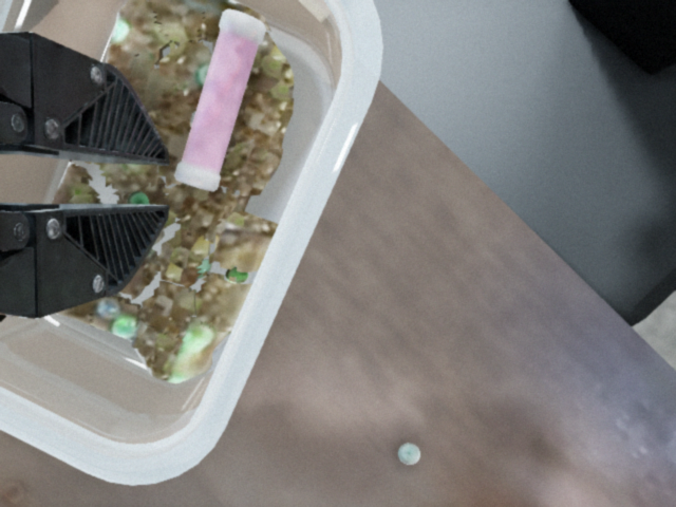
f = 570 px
Estimate the camera's range to the small pink thread spool at [224, 72]. In inches, please. Answer in a sentence.
Answer:
The distance between the camera and the small pink thread spool at [224, 72] comes out to 6.9 in.
Can you tell how far the point at [505, 53] is from the camera in inches? Answer in a sentence.
Answer:
Seen from the camera, the point at [505, 53] lies at a depth of 27.4 in.
What's the as-the-crow-flies distance from the point at [595, 220] to the small pink thread spool at [224, 72] in inches? Answer in a sentence.
Answer:
The segment joining the point at [595, 220] and the small pink thread spool at [224, 72] has a length of 25.0 in.
What is the depth value of the point at [622, 230] in inches? Tell me briefly.
Answer:
The camera depth at the point at [622, 230] is 27.6 in.
So how far away from us is the point at [126, 194] in this picture in inches? Answer in a sentence.
Answer:
The range from the camera to the point at [126, 194] is 7.7 in.
How far into the scene is the point at [595, 220], counting from the camera in inches? Answer in a sentence.
Answer:
From the lens, the point at [595, 220] is about 27.7 in away.
Camera distance of the point at [134, 101] in inches? Answer in a sentence.
Answer:
The photo places the point at [134, 101] at a depth of 6.5 in.
